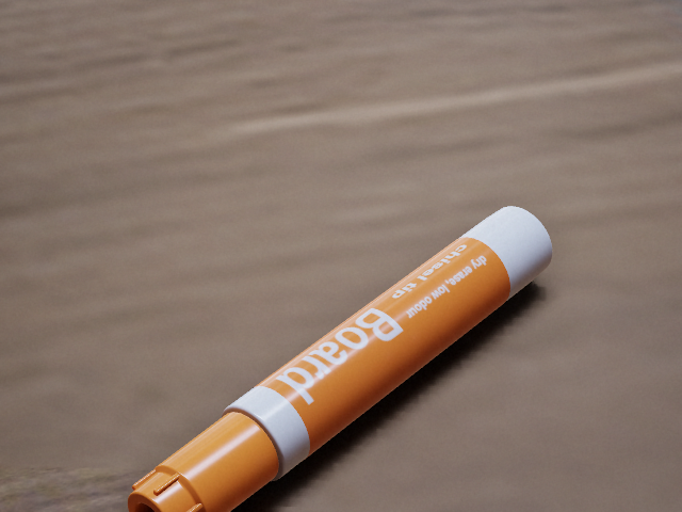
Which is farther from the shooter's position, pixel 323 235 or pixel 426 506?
pixel 323 235

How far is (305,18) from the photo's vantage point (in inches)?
20.17

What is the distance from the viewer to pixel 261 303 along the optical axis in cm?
41.1

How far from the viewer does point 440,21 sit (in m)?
0.511

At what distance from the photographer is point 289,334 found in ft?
1.322

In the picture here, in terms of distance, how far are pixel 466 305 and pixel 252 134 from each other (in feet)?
0.333

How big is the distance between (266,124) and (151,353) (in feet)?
0.312

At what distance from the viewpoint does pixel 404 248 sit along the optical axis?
42.8cm

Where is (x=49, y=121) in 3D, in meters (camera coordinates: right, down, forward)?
(-0.078, -0.036, 0.470)

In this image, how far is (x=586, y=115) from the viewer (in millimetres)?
474

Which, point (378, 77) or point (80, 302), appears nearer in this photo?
point (80, 302)

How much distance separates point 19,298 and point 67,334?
1.8 cm

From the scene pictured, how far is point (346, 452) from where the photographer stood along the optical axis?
0.373 meters

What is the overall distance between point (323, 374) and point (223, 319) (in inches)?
1.94

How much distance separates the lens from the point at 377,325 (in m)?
0.377

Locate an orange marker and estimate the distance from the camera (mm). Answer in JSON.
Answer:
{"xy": [344, 376], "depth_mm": 367}

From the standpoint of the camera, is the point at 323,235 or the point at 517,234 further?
the point at 323,235

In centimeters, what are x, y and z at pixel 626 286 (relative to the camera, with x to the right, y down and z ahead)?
(6.8, 0.7, 41.7)
